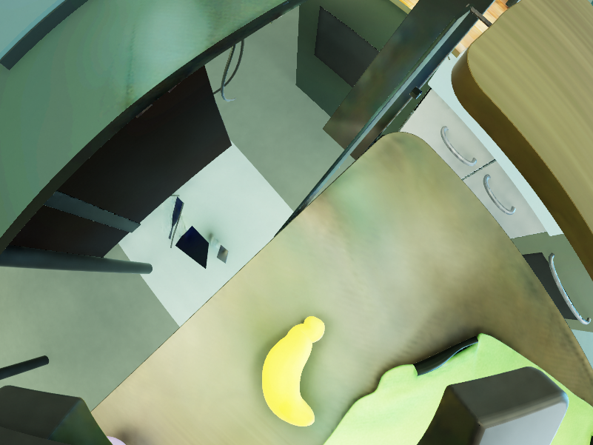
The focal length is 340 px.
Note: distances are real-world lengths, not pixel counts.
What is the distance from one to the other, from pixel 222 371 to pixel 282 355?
45mm

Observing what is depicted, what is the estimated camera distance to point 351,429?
18.9 cm

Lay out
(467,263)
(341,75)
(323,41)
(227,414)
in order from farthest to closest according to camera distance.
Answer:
(341,75) > (323,41) > (467,263) > (227,414)

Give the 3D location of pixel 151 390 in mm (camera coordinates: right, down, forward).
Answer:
(-94, 109, 191)

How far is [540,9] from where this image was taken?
0.104 m

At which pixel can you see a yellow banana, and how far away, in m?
(289,369), 0.177 m

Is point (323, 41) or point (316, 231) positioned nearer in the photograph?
point (316, 231)

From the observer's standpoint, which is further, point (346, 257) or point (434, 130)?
point (434, 130)

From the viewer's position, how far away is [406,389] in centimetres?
19.4

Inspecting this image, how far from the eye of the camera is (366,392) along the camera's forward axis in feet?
0.645

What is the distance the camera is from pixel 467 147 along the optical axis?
59.0cm

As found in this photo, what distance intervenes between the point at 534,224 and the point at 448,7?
1.826 feet

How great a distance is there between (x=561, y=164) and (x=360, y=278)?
13.9 centimetres

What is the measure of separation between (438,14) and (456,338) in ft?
0.665

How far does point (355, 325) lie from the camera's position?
20.3cm

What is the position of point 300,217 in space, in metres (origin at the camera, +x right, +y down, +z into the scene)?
(0.003, -0.003, 0.213)

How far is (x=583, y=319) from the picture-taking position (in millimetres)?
530

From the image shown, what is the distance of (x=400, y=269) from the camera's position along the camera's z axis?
210 mm
